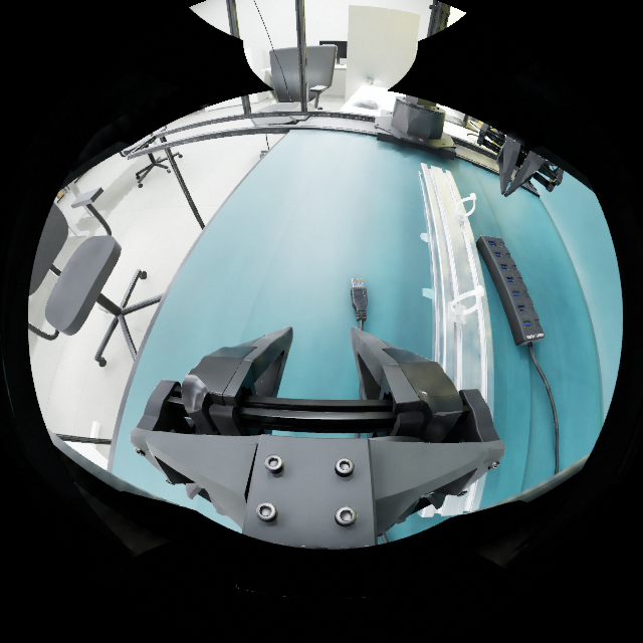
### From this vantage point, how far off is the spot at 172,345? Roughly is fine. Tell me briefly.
It's 22 centimetres away.

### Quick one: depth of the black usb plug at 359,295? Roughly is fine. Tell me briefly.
That's 24 centimetres.

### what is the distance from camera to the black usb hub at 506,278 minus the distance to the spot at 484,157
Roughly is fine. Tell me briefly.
About -23 centimetres.

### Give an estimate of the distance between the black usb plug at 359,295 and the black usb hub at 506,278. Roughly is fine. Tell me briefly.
My estimate is 21 centimetres.

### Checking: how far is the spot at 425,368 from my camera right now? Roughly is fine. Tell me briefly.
It's 9 centimetres away.

